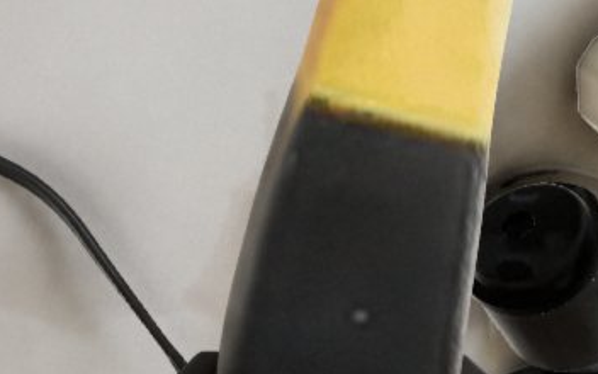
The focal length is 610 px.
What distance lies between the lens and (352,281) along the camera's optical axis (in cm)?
5.6

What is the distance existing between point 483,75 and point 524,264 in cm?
8.1

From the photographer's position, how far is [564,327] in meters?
0.125

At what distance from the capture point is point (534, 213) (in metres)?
0.130

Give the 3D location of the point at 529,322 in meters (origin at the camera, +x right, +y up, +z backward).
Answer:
(0.048, -0.028, -0.126)

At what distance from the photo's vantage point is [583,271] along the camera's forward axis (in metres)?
0.119

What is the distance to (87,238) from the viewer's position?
0.430 ft

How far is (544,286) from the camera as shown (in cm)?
12.2

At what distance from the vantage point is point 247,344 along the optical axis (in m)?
0.061

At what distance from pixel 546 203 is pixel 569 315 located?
0.024m

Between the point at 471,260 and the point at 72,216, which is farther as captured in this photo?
the point at 72,216

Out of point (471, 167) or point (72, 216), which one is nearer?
point (471, 167)

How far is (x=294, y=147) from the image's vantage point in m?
0.056

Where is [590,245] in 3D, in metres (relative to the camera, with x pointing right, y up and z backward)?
(0.059, -0.012, -0.122)

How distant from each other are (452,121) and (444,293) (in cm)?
1.6
